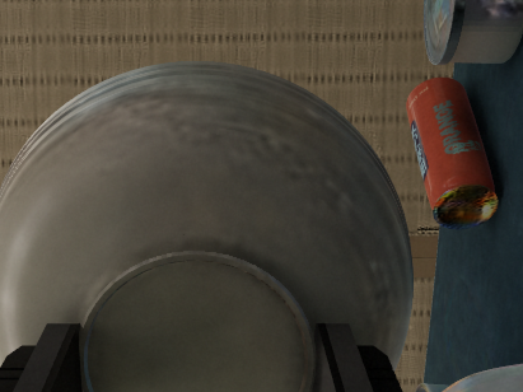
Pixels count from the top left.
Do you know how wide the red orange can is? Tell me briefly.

Edge to edge, the red orange can spans 57mm.

